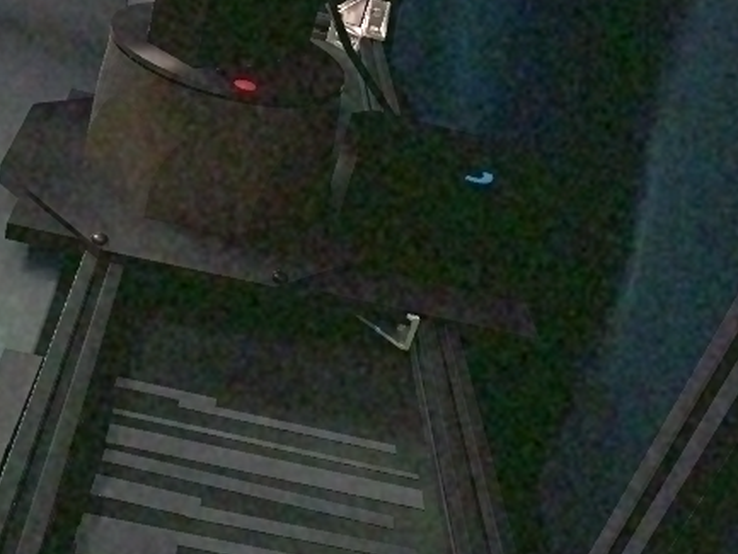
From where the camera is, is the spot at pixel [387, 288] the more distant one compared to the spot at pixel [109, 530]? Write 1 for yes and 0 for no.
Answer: 1
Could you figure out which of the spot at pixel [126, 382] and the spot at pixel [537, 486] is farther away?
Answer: the spot at pixel [537, 486]
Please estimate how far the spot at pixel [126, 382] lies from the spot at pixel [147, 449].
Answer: 1.7 inches
